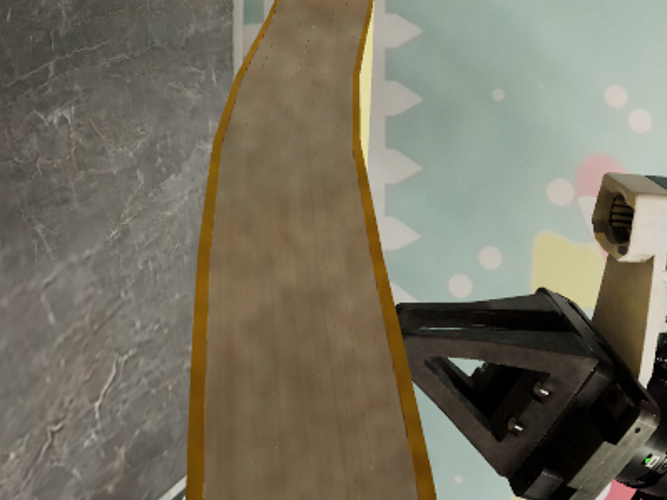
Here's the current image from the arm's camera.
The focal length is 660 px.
Please report the distance between the lens and the spot at pixel (631, 204). Use cm. A rough figure will do. Write numbers in words. Twenty-four centimetres
depth of the spot at pixel (351, 76)
Use cm. A rough figure will do. Write numbers in words. Nine centimetres
How long would a straight line from the spot at pixel (410, 194) to the spot at pixel (351, 76) be? Use cm. A rough figure will do. Write numbers in words. Forty-nine centimetres
